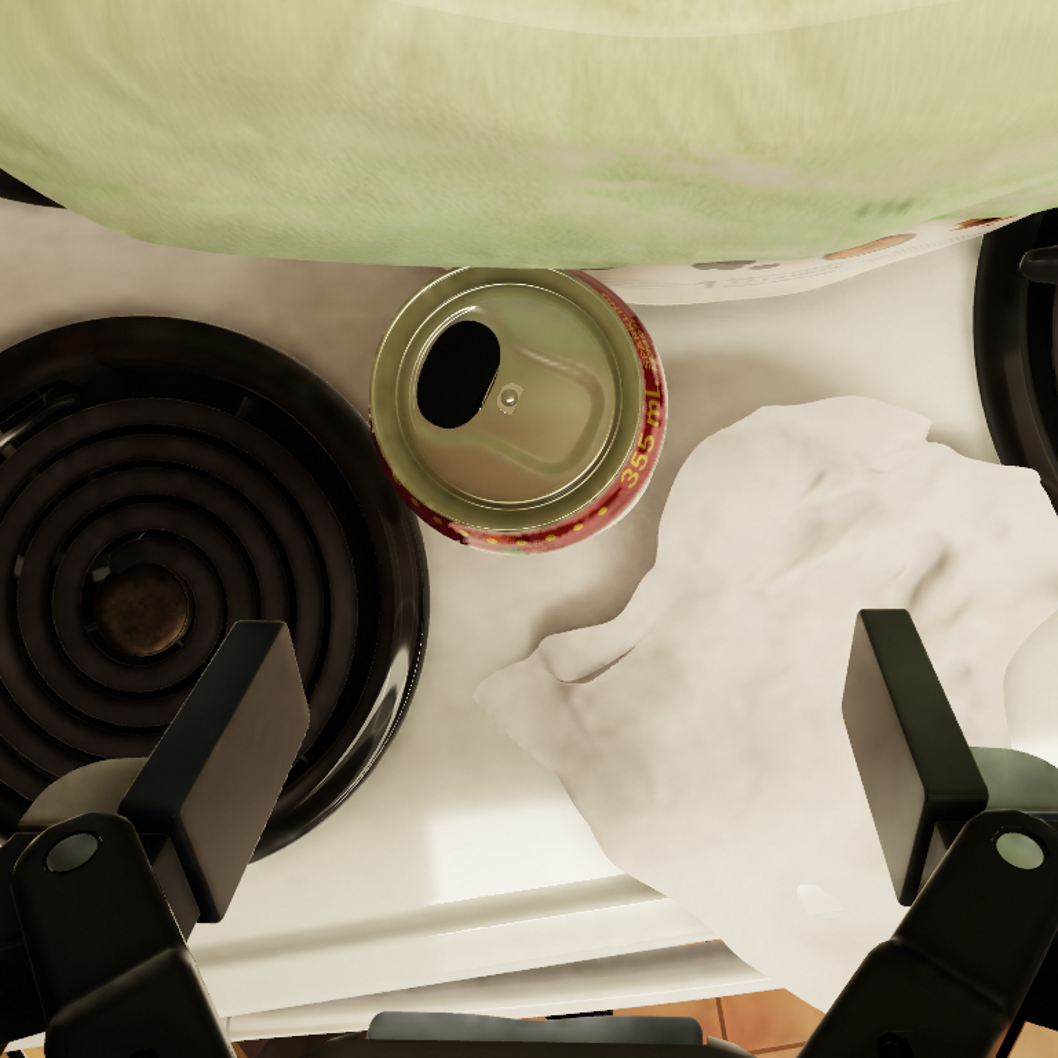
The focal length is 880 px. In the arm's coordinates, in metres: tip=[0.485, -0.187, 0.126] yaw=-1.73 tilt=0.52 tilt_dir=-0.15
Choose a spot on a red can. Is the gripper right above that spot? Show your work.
Red can: pixel (481, 389)
Going straight down, the gripper lands at: (608, 566)
Offset right in the picture ~ -0.039 m
Offset up in the picture ~ 0.056 m
Picture right, in the arm's axes = (cos(yaw), sin(yaw)) = (cos(-1.73), sin(-1.73)) = (-0.159, -0.987)
Picture up, in the arm's axes = (-sin(yaw), cos(yaw)) = (0.987, -0.159)
Move = offset right * picture right + offset up * picture up = -0.039 * (-0.159, -0.987) + 0.056 * (0.987, -0.159) = (0.061, 0.030) m
Goal = tip + move = (0.485, -0.187) + (0.061, 0.030) = (0.546, -0.157) m
Length of the move = sqrt(0.061**2 + 0.030**2) = 0.068 m
Lined up (within 0.02 m)? 0.068 >= 0.02, so no
